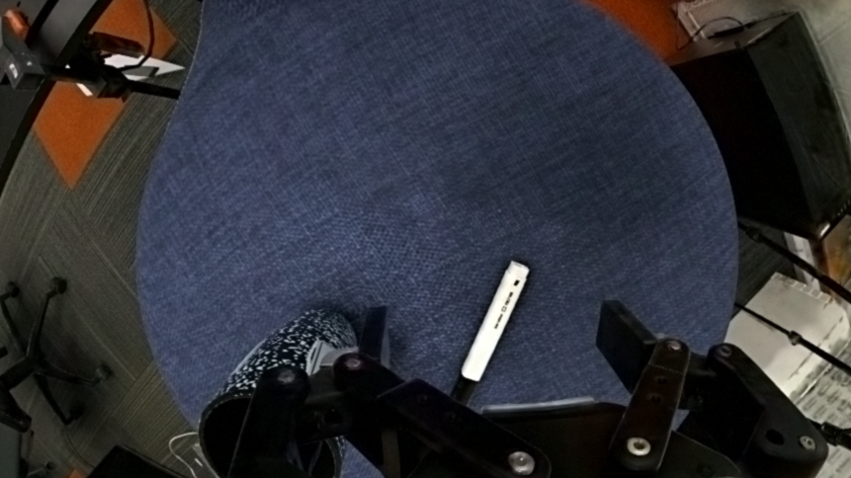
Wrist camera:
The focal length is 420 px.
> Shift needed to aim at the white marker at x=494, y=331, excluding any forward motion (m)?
0.031 right, 0.087 down
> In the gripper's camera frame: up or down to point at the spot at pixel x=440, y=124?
up
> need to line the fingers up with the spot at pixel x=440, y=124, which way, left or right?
left
